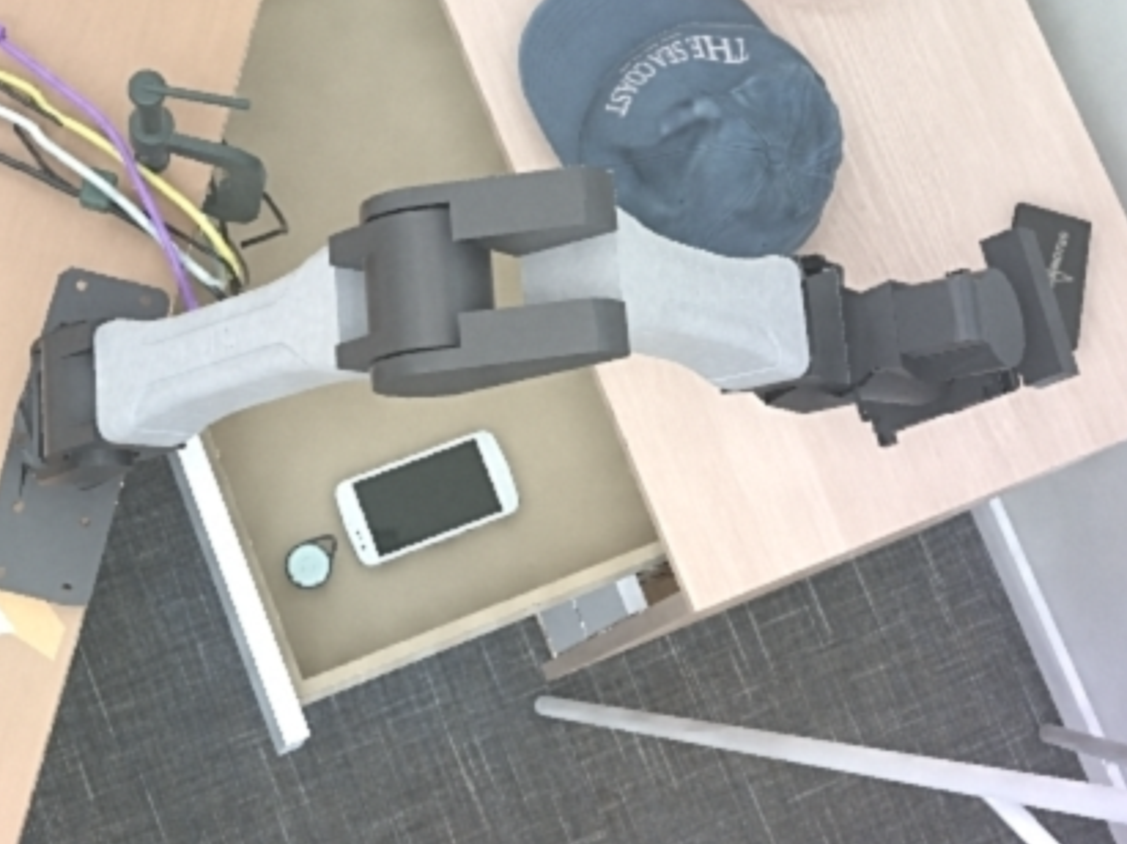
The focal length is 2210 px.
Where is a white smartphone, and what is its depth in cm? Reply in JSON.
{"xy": [418, 497], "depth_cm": 161.9}
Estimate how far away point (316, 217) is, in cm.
166.9
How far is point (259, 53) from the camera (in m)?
1.695
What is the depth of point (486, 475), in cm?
163.0
